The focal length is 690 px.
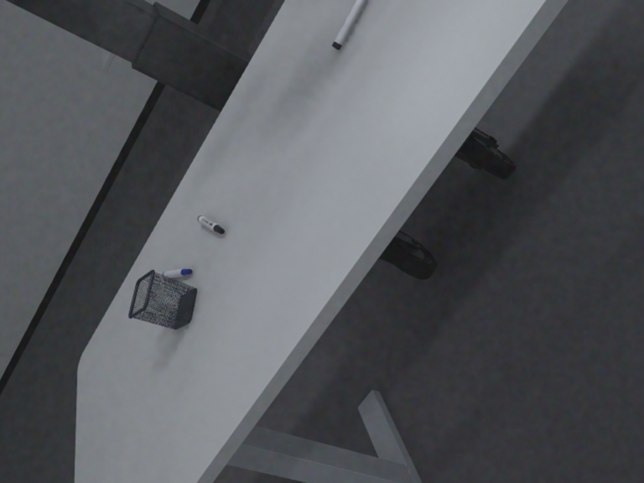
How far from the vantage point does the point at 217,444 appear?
3.268 ft

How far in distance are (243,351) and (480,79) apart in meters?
0.519

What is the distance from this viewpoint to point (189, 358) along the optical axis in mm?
1186

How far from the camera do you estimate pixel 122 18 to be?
1.509m

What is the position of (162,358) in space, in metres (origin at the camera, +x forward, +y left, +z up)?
(1.292, 0.303, -0.222)

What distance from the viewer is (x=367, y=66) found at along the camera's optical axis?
3.365 ft

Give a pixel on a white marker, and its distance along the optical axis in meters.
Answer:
[349, 23], 1.105 meters

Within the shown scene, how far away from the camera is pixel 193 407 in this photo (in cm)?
110.7

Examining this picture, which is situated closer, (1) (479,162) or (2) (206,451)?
(2) (206,451)

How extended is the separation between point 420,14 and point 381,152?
20.7 centimetres

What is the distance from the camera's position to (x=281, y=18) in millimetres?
1407

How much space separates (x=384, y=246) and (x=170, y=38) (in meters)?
0.933

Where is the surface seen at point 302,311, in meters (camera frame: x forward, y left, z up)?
(0.933, 0.027, -0.095)

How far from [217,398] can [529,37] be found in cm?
66.7

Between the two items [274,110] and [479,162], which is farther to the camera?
[479,162]

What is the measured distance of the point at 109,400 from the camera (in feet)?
4.783

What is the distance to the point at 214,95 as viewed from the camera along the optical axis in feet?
5.428

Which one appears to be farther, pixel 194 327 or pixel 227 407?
pixel 194 327

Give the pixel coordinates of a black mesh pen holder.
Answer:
(184, 312)
